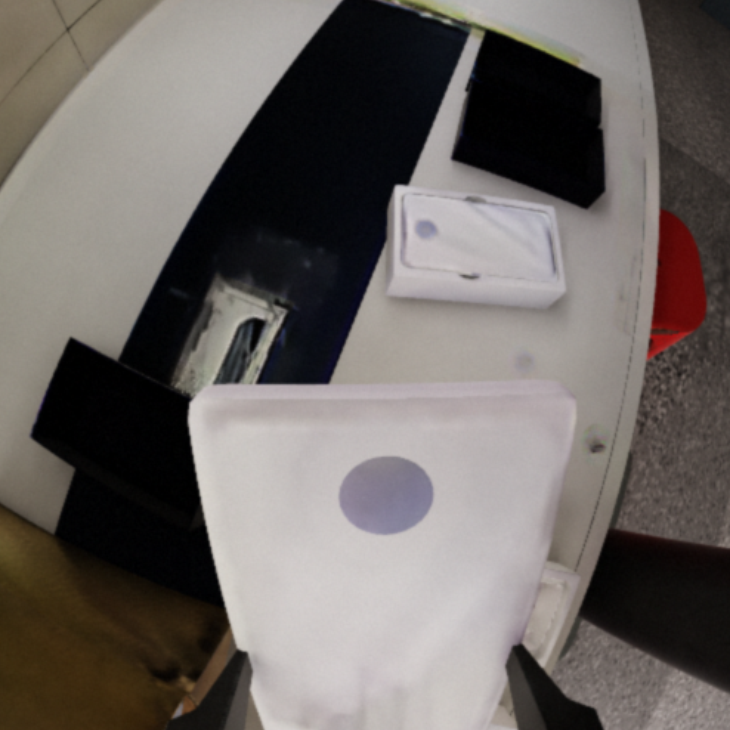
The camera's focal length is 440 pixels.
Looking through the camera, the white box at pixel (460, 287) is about 38.9 cm away.
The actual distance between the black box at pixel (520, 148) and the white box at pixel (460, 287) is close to 23.2 cm.
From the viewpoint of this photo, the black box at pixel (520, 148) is 46.8 cm away.
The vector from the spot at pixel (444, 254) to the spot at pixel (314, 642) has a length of 34.2 cm.
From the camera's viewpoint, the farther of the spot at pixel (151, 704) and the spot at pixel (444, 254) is the spot at pixel (444, 254).
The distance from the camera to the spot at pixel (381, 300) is 41.6 cm.
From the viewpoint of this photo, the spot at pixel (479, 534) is 8.7 cm away.
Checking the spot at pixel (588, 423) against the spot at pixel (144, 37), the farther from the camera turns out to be the spot at pixel (144, 37).
